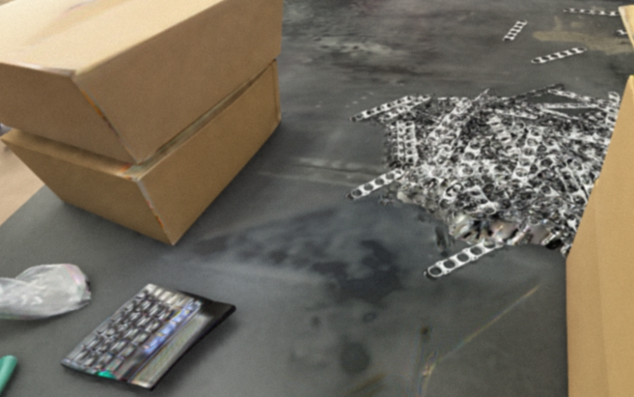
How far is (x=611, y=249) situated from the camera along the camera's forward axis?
1.118ft

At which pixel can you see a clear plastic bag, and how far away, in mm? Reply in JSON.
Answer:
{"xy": [10, 298], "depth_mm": 536}

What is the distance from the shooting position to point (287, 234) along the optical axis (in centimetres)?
62.7

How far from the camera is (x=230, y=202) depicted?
2.253 ft

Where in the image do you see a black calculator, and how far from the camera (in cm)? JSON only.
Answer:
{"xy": [117, 354], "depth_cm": 50.2}

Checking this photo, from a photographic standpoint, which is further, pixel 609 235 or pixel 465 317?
pixel 465 317

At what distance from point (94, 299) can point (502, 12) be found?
40.81 inches

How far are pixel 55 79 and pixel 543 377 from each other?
22.04 inches

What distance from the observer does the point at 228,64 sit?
2.064ft

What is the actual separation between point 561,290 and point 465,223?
0.129m

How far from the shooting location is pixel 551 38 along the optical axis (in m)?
0.965

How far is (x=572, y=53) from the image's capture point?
35.52 inches

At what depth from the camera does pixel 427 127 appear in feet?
2.488

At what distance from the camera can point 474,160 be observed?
2.112 ft

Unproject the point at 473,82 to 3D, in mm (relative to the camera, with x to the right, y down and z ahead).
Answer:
(290, -215, 867)

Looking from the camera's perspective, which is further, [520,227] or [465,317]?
[520,227]

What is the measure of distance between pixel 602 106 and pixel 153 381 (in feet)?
2.533

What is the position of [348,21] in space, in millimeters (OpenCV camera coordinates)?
(78, -433, 1142)

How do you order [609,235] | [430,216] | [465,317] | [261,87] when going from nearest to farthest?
[609,235]
[465,317]
[430,216]
[261,87]

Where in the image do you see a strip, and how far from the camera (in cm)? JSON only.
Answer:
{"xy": [507, 135], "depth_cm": 64.7}

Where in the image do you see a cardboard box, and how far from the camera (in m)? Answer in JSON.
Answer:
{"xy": [196, 36], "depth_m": 0.561}
